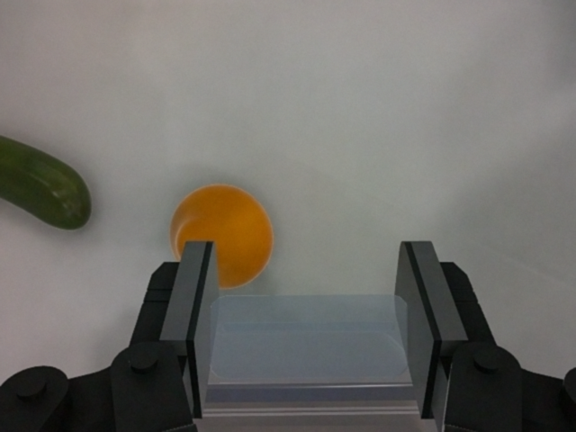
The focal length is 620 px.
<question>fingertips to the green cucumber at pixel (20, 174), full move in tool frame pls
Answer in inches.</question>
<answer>left by 7.2 inches, down by 3.8 inches, forward by 9.6 inches</answer>
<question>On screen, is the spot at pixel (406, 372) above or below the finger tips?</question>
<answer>below</answer>
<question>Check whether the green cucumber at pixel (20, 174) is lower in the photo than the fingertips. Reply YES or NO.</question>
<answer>NO</answer>
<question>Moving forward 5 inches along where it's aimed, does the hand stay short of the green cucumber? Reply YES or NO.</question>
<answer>YES</answer>
